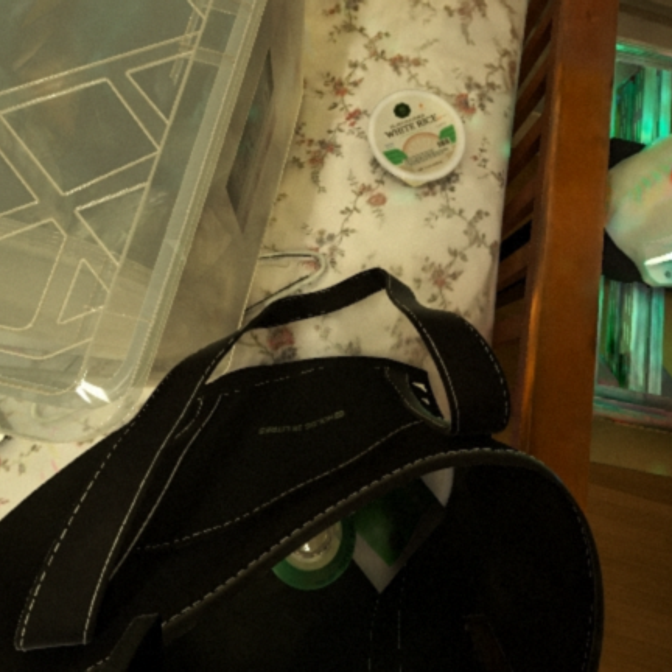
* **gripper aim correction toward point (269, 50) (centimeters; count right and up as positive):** [-5, +34]
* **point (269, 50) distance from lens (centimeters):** 32
